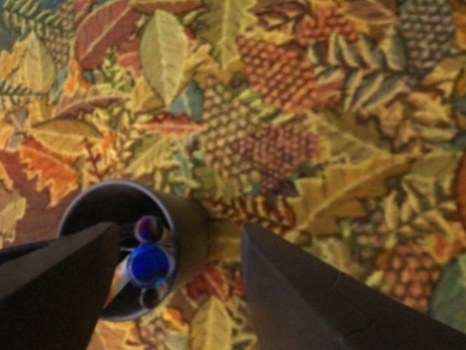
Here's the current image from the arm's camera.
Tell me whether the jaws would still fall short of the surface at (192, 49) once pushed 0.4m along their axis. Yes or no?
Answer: No.
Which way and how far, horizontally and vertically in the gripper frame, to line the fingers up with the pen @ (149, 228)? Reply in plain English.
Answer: The gripper should go 0.014m to the left and 0.016m down.
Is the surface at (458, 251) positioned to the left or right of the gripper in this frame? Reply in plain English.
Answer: The answer is right.
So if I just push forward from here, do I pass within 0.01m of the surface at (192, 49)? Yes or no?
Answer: No.
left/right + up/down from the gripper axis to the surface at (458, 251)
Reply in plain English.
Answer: In the gripper frame, pointing the fingers straight at the surface at (458, 251) calls for a shift of 0.172m to the right and 0.076m down.
